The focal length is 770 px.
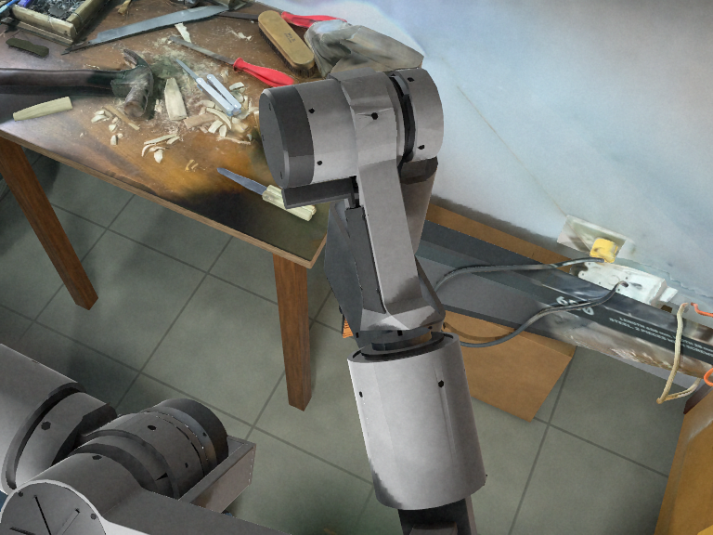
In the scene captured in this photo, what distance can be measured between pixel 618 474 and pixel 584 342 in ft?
1.405

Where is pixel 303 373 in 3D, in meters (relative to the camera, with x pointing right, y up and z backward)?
(-0.110, -0.219, -1.580)

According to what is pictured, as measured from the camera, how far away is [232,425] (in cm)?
172.5

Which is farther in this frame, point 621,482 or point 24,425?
point 621,482

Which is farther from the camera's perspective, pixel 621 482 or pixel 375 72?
pixel 621 482

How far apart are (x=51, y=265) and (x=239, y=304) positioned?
1.606 ft

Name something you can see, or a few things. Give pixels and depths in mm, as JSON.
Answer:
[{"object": "wooden brush", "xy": [282, 35], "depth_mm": 1307}, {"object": "large grey blade", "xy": [189, 14], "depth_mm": 1368}]

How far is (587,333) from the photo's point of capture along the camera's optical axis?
56.78 inches

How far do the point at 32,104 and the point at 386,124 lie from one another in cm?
99.0

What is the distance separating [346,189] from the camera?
46.6 cm

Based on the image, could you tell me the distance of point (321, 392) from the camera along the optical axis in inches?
69.84

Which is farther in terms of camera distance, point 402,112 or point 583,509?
point 583,509

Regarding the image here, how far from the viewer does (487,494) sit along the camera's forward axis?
1.664 meters

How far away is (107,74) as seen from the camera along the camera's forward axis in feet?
4.097

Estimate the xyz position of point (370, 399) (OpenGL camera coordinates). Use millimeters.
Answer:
(9, -79, -461)

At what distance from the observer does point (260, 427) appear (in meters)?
1.725

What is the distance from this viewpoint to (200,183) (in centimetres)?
117.8

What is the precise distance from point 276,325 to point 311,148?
1.449 metres
